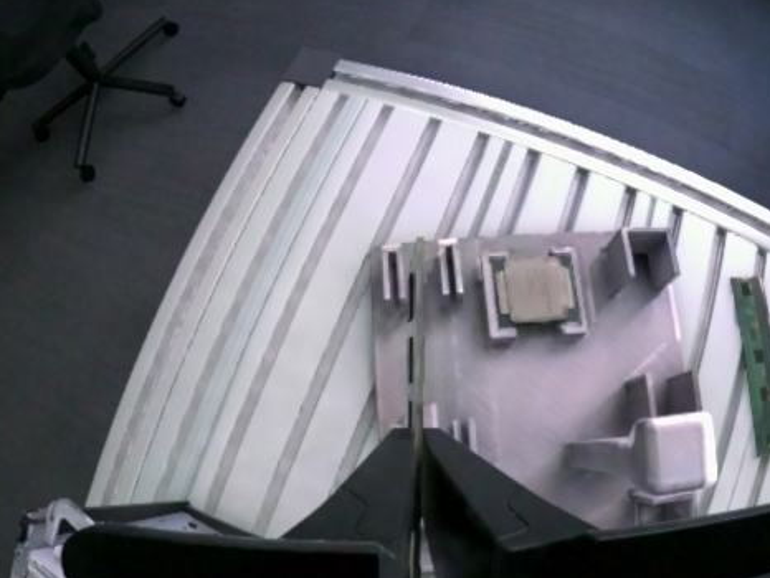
(1) Is the cpu more than 0.8 inches wide, edge to edge?
Solution: Yes
(2) how far away is the cpu from the camera in this shot
Answer in inches. Answer in a sentence.
Solution: The distance from the camera to the cpu is 12.5 inches.
